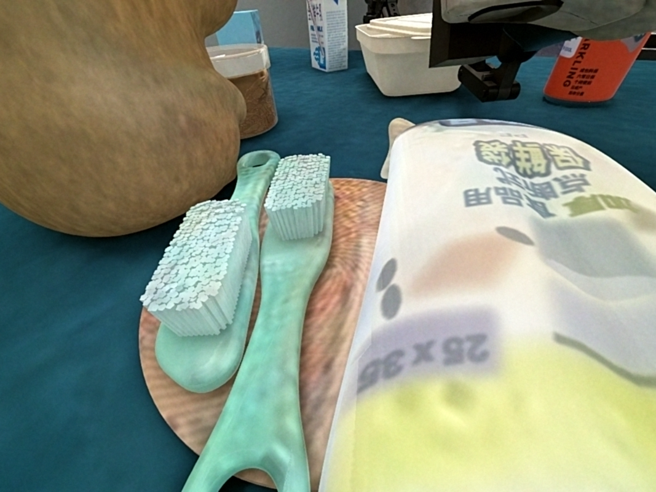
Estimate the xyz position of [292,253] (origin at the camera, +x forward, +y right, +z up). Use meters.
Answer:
(0.116, -0.015, -0.003)

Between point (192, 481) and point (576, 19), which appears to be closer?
point (192, 481)

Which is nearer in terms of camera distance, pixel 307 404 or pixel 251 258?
pixel 307 404

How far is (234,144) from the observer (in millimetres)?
163

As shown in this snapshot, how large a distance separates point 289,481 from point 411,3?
0.862m

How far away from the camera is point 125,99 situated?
0.111 m

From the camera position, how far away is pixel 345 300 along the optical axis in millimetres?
108

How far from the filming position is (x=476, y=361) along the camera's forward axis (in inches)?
1.81

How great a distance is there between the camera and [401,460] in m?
0.039

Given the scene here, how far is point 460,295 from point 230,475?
7.1cm

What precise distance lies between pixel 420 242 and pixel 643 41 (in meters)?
0.329

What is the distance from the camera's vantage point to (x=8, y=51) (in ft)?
0.301

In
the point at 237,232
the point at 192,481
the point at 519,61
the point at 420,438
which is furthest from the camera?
the point at 519,61

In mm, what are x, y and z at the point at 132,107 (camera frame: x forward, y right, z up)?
(113, -82, 58)

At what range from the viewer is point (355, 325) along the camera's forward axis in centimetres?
10.0

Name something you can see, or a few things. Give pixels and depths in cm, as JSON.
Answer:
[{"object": "green long handled brush", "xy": [268, 404], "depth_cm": 7.3}]

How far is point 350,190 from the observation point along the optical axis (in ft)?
0.551

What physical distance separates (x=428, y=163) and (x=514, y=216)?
0.132ft
